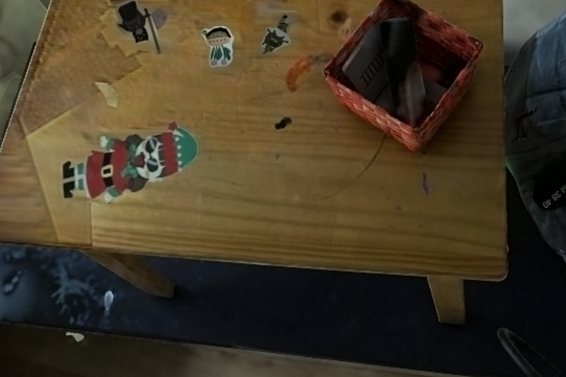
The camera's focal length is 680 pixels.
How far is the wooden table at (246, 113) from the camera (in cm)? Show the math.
Actual size: about 60.7 cm
Edge pixels: (12, 113), (504, 113)
Size in the image = 504 - 12 = 492 px
Depth = focal length * actual size / size in the image = 680 * 60.7 / 492 = 83.9 cm
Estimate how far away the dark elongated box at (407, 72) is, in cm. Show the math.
Actual size: about 3.8 cm
Edge pixels: (387, 76), (420, 70)
Size in the image = sqrt((420 - 387)^2 + (76 - 70)^2) = 34 px
Depth = focal length * actual size / size in the image = 680 * 3.8 / 34 = 76.0 cm
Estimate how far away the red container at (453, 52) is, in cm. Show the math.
Actual size: about 14.0 cm
Edge pixels: (367, 121), (437, 15)
Size in the image = sqrt((437 - 367)^2 + (121 - 15)^2) = 127 px
Depth = focal length * actual size / size in the image = 680 * 14.0 / 127 = 75.0 cm
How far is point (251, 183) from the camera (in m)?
0.777
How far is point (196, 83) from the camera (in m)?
0.848
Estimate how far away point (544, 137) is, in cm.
78.4
